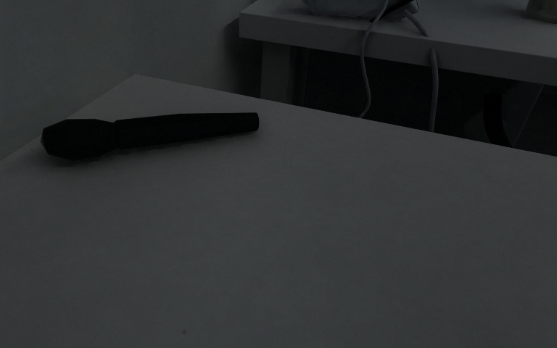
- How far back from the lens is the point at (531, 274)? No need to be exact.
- 19 centimeters.
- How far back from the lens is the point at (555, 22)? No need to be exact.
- 57 centimeters.
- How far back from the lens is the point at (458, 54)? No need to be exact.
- 47 centimeters.
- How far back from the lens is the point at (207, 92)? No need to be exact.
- 33 centimeters.
